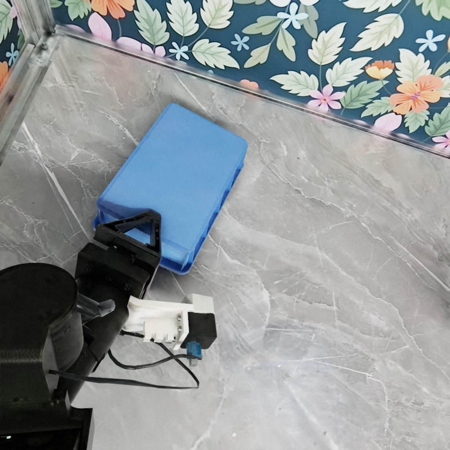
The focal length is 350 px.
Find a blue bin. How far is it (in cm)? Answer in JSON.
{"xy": [183, 153], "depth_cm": 43.9}
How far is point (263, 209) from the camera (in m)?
0.515
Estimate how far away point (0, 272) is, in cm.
22.7
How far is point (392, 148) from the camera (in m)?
0.609
